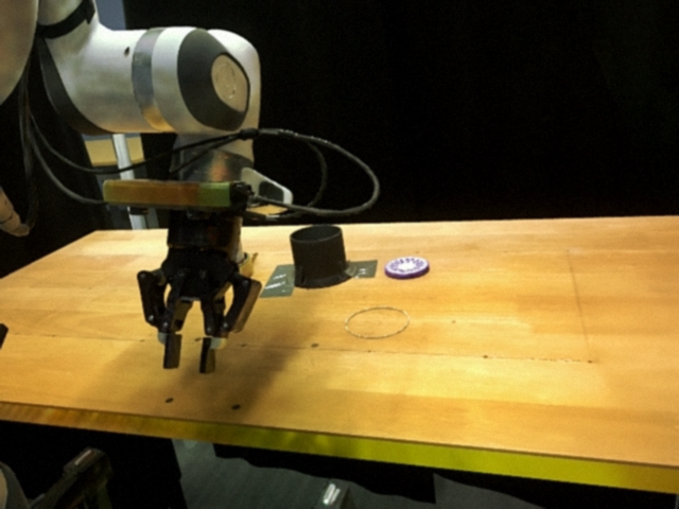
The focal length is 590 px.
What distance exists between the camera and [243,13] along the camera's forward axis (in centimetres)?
126.9

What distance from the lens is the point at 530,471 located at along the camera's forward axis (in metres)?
0.491

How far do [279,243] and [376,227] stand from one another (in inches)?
7.00

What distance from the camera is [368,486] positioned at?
163.7cm

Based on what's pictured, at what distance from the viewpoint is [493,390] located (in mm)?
567

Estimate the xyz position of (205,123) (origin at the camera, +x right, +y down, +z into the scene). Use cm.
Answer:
(-12.5, -12.2, 55.1)

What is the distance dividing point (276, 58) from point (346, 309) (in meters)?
0.721

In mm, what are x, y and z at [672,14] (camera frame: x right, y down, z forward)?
(584, -422, 1036)

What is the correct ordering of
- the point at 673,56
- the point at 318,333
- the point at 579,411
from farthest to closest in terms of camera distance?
the point at 673,56 > the point at 318,333 > the point at 579,411

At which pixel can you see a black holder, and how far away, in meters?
[327,260], 0.850 meters

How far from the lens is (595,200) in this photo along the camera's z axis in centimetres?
121.3

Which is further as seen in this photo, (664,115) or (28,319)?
(664,115)

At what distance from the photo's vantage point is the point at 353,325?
0.731 metres

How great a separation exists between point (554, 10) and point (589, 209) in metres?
0.400

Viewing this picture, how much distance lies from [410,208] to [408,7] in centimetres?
41.7

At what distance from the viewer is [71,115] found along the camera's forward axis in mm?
563

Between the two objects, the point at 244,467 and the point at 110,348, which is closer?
the point at 110,348

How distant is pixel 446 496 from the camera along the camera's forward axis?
159.1cm
